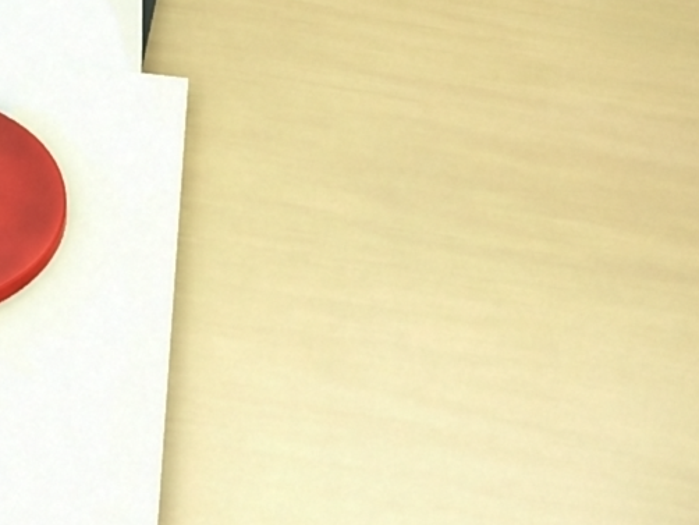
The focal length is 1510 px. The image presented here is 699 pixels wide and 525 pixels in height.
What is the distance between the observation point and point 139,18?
1.843 feet

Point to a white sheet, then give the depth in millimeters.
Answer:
[53, 458], 422 millimeters

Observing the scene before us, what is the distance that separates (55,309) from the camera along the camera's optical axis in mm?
460

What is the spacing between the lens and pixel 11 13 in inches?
21.87

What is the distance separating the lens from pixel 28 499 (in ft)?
1.350

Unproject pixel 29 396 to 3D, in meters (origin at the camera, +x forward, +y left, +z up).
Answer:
(0.436, 0.094, -0.039)

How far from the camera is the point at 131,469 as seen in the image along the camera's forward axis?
423 mm

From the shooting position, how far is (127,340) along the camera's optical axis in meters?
0.456

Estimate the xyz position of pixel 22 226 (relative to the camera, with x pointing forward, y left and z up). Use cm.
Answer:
(47.3, 10.3, 1.2)

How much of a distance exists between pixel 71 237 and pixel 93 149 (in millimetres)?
41

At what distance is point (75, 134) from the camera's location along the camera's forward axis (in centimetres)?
51.4

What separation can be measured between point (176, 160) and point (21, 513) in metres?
0.150

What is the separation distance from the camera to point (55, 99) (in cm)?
52.4
